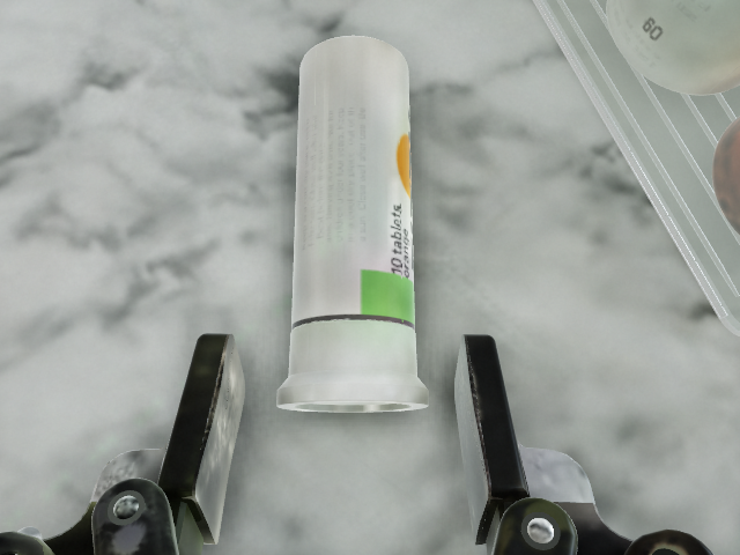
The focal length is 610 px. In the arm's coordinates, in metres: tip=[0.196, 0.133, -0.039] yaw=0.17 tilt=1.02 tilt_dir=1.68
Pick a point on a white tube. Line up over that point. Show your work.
White tube: pixel (334, 258)
Going straight down, the gripper lands at: (345, 355)
Offset right in the picture ≈ -0.004 m
Offset up in the picture ≈ 0.018 m
Picture right, in the arm's axes = (cos(yaw), sin(yaw)) = (cos(0.17), sin(0.17)) = (0.986, 0.169)
Picture up, in the arm's axes = (-sin(yaw), cos(yaw)) = (-0.169, 0.986)
Move = offset right * picture right + offset up * picture up = -0.004 * (0.986, 0.169) + 0.018 * (-0.169, 0.986) = (-0.007, 0.017) m
Target = tip + move = (0.196, 0.133) + (-0.007, 0.017) = (0.189, 0.150) m
Distance to move = sqrt((-0.007)^2 + 0.017^2) = 0.018 m
Lined up before moving (within 0.02 m)? 0.018 < 0.02, so yes
